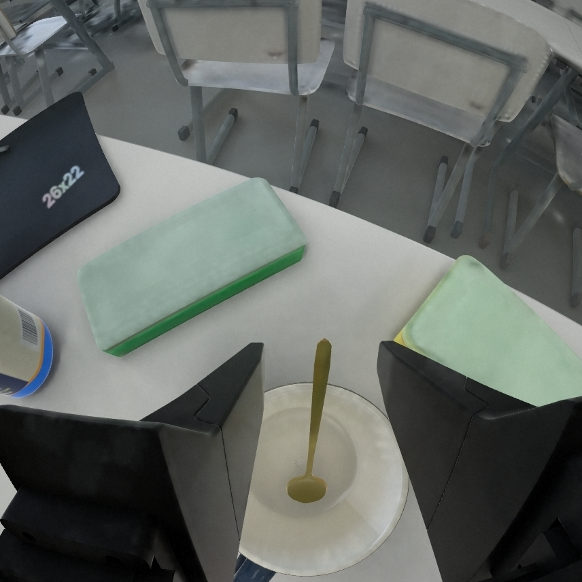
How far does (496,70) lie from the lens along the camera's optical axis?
0.579 meters

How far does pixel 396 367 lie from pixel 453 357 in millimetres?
126

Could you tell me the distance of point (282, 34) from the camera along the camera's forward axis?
0.676 metres

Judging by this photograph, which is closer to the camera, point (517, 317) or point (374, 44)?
point (517, 317)

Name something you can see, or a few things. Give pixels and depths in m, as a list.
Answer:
- chair (269, 5): 0.584 m
- green rectangular block (115, 286): 0.222 m
- gold spoon (301, 487): 0.191 m

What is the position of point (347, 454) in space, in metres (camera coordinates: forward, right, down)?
(0.210, 0.036, 0.103)

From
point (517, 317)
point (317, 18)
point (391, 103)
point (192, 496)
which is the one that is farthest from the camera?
point (391, 103)

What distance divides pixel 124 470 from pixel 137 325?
7.95 inches

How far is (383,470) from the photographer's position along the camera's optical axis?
0.147 metres

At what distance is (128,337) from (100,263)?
2.22 inches

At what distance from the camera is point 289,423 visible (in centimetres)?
21.8

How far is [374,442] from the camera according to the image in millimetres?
155

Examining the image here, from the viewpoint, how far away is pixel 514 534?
0.044 m

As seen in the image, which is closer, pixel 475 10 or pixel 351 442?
pixel 351 442

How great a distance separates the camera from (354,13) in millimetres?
615

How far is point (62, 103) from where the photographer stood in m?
0.353

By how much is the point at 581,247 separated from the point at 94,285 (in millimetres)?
1644

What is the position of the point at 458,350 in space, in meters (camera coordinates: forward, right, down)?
(0.197, 0.100, 0.035)
